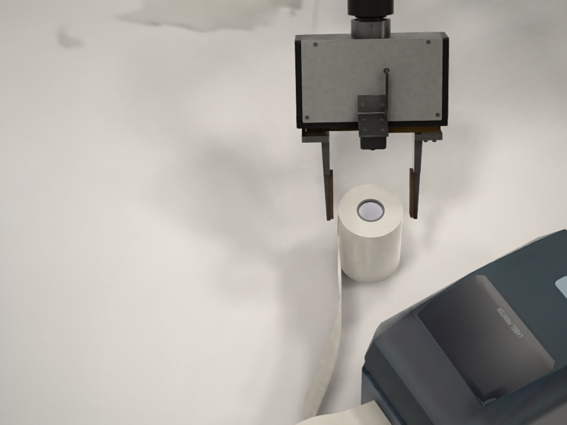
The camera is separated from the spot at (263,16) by 143 cm.
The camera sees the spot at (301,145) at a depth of 132 cm.
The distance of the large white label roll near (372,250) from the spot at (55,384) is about 33 cm.
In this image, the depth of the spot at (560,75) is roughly 136 cm.
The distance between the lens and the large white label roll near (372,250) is 117 cm.
